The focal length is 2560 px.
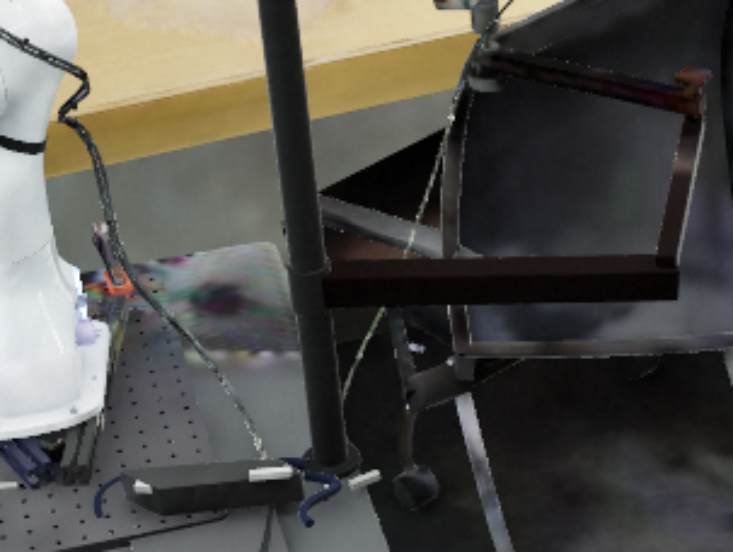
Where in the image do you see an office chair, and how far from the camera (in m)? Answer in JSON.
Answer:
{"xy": [615, 35], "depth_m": 2.985}

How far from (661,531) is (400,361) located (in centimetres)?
55.4

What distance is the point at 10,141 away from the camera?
2539mm

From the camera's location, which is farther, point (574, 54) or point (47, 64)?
point (574, 54)

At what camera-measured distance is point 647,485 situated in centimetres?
364.7

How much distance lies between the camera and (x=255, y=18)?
10.553 feet

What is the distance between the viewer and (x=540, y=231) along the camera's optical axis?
310.4 centimetres

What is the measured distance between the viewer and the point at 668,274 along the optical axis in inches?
95.35

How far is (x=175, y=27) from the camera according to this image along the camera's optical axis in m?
3.214

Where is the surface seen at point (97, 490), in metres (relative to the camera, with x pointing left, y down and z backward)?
(0.265, 0.212, -2.537)

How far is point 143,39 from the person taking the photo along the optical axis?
10.481ft

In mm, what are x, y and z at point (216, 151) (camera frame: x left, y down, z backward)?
(220, -183, -3790)

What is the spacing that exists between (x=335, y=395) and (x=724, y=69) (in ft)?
3.023

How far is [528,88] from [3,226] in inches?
27.41

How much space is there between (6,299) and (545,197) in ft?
2.523

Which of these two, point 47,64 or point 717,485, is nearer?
point 47,64

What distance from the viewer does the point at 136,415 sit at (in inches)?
103.82
